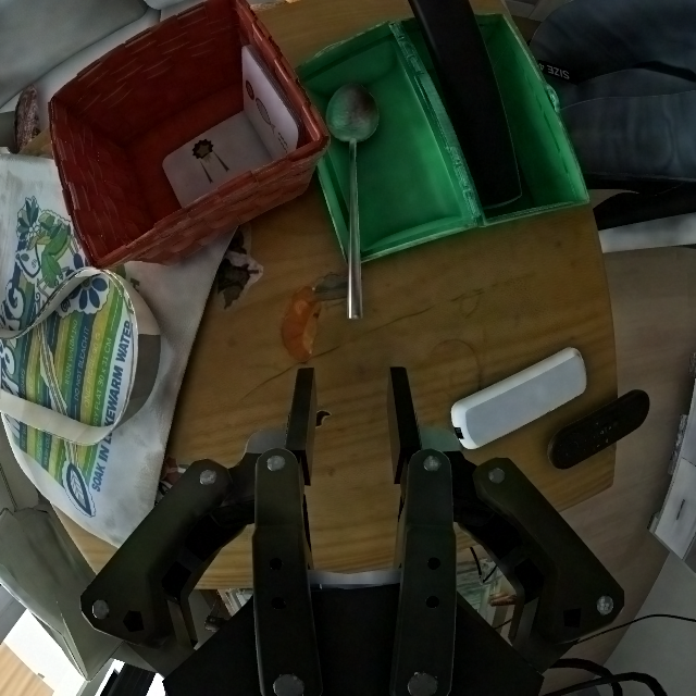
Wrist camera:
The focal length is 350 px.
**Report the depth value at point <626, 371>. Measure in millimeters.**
1205

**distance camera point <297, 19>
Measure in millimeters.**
186

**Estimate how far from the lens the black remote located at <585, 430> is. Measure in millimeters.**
230

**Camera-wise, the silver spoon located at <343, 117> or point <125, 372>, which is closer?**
silver spoon located at <343, 117>

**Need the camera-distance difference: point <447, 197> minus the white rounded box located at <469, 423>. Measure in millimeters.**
-39

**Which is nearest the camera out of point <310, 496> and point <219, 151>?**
point <219, 151>

